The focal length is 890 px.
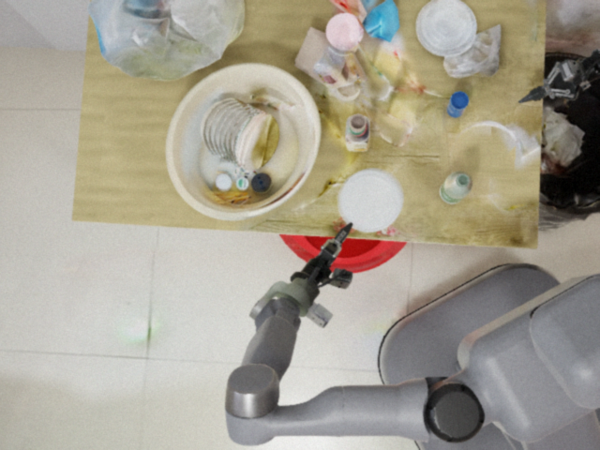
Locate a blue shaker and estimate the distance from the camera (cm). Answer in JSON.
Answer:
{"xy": [457, 104], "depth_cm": 204.3}

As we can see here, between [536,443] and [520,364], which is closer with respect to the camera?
[520,364]

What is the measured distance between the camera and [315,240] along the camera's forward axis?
2719 mm

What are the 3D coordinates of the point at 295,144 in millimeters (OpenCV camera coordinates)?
(-10, -190, 2100)

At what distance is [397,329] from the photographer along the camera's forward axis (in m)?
2.493

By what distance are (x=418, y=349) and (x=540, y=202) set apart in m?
0.520

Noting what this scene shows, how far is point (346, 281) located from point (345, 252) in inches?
29.76

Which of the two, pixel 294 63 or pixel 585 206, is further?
pixel 585 206

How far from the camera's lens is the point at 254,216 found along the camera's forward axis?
195.5 centimetres

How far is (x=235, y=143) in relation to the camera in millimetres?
2027

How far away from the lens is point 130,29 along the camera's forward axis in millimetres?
1896

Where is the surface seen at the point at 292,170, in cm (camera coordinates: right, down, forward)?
(-1.7, -12.9, 209.3)

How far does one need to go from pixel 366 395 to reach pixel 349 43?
2.843 feet

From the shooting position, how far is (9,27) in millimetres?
2664

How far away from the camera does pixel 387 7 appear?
2082 millimetres

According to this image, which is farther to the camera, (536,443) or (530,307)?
(536,443)

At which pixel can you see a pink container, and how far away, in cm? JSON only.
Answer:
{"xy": [345, 27], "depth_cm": 203.1}

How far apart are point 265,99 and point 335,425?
0.875m

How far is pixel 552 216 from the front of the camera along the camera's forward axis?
7.807 ft
